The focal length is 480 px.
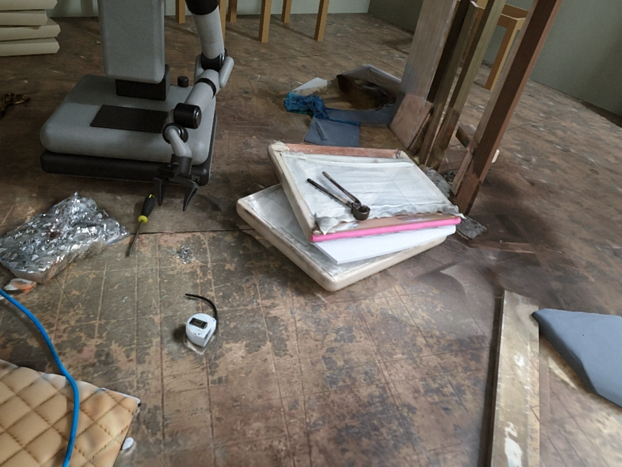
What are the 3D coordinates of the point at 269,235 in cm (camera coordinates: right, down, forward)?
(-11.8, 0.6, 136.4)

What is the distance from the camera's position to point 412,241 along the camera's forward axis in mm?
1349

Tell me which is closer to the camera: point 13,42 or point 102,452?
point 102,452

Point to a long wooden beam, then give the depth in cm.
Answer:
(512,409), 104.3 cm

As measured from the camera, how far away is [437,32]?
1.844 meters

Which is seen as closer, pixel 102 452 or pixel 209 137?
pixel 102 452

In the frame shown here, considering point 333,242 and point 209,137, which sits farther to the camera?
point 209,137

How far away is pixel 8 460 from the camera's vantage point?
810 millimetres

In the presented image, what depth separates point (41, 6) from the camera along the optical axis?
216.4 centimetres

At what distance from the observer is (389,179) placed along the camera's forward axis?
60.50 inches

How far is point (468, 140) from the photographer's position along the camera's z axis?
1736 millimetres

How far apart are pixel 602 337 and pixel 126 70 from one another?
1507mm

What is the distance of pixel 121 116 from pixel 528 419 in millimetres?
1353

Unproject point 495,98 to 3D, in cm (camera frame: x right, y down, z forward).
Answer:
(61.8, -45.2, 160.4)

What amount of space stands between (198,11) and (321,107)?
39.92 inches

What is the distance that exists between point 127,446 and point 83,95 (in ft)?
3.739

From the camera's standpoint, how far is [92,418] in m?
0.895

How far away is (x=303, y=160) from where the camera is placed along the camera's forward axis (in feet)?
5.072
